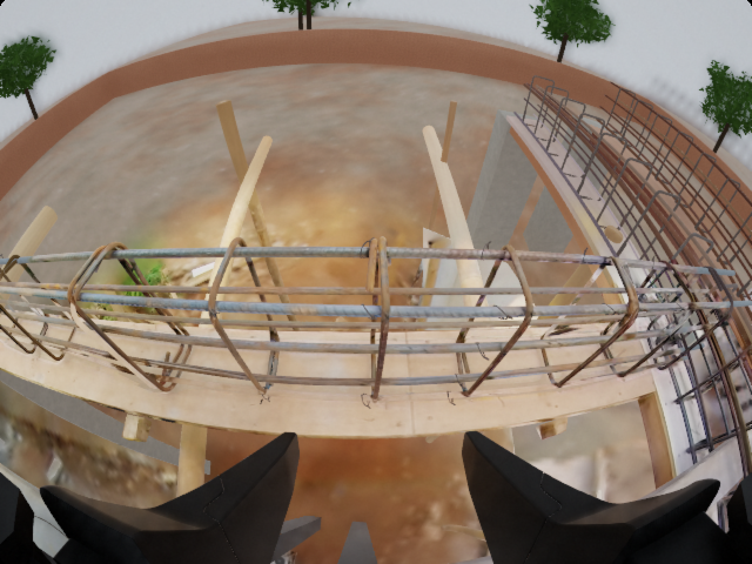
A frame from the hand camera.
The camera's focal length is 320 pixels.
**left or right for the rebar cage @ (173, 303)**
left

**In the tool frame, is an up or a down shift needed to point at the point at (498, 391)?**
down

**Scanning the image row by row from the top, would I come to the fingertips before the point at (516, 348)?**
No.

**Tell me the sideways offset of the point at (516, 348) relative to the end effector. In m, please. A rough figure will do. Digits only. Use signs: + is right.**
0.17

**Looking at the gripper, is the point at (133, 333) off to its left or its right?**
left

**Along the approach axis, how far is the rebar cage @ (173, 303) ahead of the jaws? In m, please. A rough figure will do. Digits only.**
0.19

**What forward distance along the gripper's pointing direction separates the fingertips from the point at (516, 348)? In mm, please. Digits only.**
253

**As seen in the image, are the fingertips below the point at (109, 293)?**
Yes.

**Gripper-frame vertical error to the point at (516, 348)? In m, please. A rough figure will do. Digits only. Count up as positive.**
-0.06

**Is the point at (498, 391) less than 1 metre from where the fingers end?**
Yes.

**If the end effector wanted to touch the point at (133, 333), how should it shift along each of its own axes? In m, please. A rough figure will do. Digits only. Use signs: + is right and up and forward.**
(-0.32, -0.04, 0.23)

